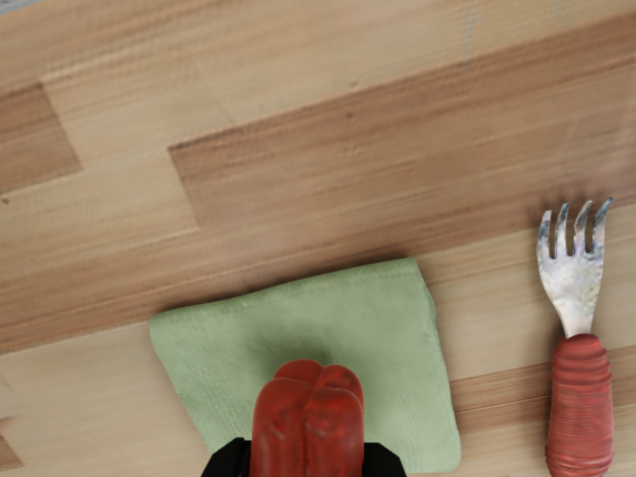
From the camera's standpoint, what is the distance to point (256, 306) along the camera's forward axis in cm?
12.2

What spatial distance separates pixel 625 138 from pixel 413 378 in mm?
110

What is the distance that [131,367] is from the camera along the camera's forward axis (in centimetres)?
14.4

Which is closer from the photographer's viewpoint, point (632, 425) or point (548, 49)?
point (548, 49)

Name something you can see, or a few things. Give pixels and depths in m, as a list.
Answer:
- red bell pepper (327, 417): 0.091 m
- fork (586, 455): 0.126 m

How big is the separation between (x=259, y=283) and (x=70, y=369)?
93mm

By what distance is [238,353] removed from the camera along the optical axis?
0.422 ft

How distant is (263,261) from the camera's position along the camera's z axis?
0.125 metres

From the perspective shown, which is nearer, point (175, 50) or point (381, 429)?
point (175, 50)

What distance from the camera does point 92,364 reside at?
0.474 feet

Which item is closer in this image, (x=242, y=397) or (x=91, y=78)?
(x=91, y=78)

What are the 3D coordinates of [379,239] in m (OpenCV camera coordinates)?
(0.022, 0.000, 0.120)

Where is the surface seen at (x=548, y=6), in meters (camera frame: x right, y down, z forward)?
(0.068, -0.068, 0.094)

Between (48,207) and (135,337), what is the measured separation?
5.8cm

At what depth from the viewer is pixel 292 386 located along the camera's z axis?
0.333 feet

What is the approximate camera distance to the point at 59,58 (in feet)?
0.354

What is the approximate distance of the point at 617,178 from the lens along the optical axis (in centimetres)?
10.8

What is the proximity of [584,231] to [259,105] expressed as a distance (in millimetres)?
119
